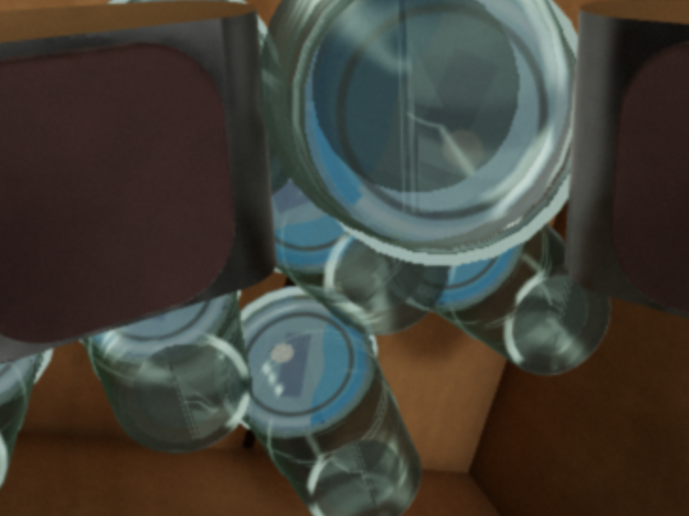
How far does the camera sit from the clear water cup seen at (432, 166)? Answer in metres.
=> From where the picture was taken, the clear water cup seen at (432, 166) is about 0.115 m away.
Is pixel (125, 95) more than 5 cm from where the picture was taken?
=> Yep.
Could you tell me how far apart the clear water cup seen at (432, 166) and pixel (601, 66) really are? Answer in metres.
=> A string stretched from the clear water cup seen at (432, 166) to pixel (601, 66) would measure 0.023 m.
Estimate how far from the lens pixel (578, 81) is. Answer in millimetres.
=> Pixel (578, 81) lies at roughly 114 mm from the camera.
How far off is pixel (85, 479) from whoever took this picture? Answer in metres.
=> From the viewpoint of this photo, pixel (85, 479) is 0.326 m away.
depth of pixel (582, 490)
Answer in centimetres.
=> The depth of pixel (582, 490) is 32.7 cm.
